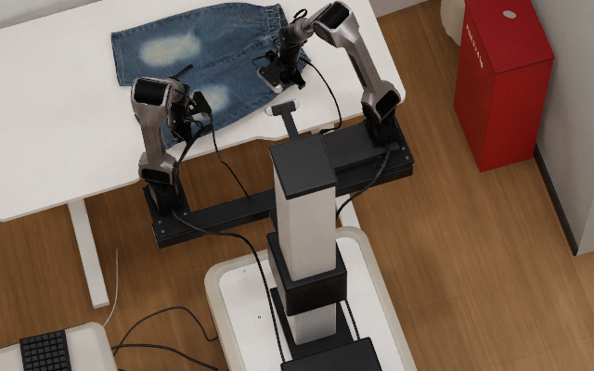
What depth would a depth sensor at the camera report for point (470, 76) (cm)? Format: JSON Answer: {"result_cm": 518}
What depth would a depth sensor at the camera report for point (557, 305) (cm)? Format: JSON Answer: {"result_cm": 520}
What depth would a depth sensor at the camera report for point (236, 29) (cm)? Format: JSON Answer: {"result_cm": 480}
What depth would a depth sensor at the camera report for point (473, 357) (cm)? Format: JSON Answer: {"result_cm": 512}
